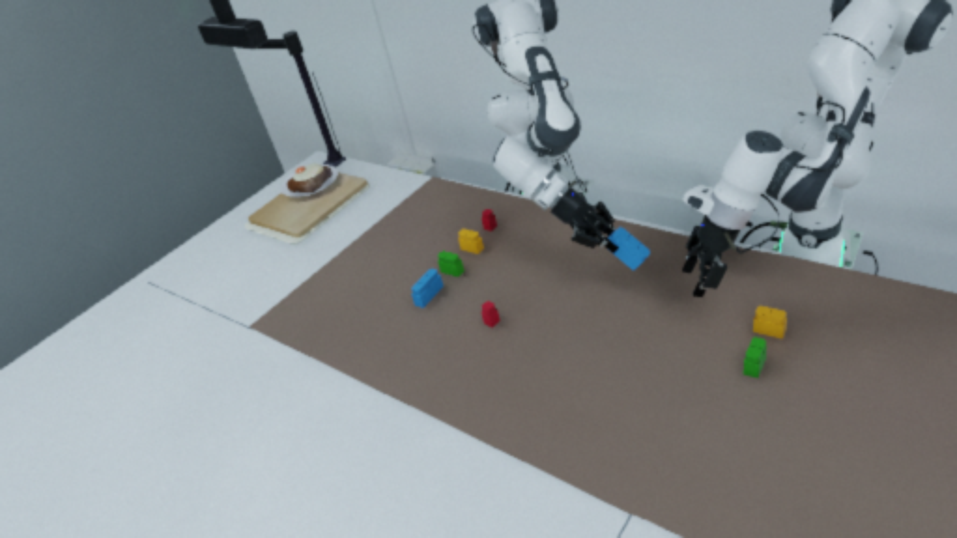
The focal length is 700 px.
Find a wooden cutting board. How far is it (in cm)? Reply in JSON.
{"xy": [298, 226], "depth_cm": 219.6}
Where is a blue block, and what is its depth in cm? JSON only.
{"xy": [634, 256], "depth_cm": 158.3}
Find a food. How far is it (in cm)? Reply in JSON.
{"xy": [316, 176], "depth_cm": 232.7}
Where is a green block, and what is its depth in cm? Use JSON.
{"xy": [754, 355], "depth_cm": 140.6}
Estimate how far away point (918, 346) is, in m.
1.42
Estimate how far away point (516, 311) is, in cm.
173.2
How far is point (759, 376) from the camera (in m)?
1.43
